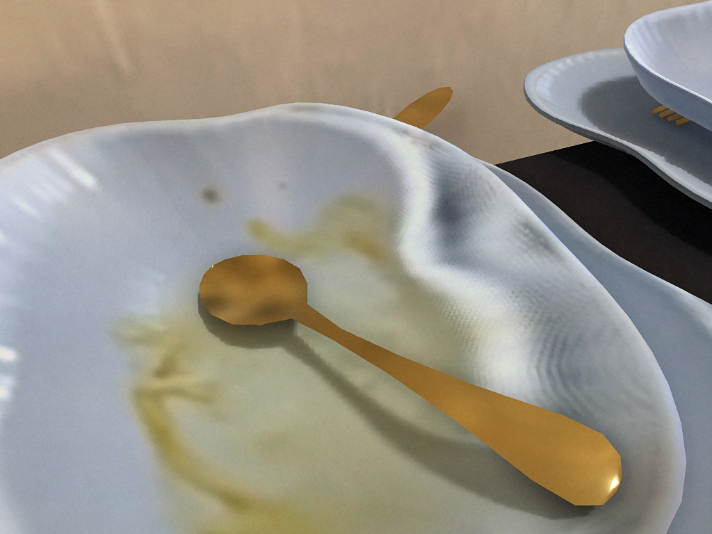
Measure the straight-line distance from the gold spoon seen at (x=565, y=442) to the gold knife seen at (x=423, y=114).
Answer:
19.3 cm
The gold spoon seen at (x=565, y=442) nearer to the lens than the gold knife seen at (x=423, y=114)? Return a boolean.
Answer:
true
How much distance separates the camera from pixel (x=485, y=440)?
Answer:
9.8 cm
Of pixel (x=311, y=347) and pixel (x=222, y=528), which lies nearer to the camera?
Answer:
pixel (x=222, y=528)
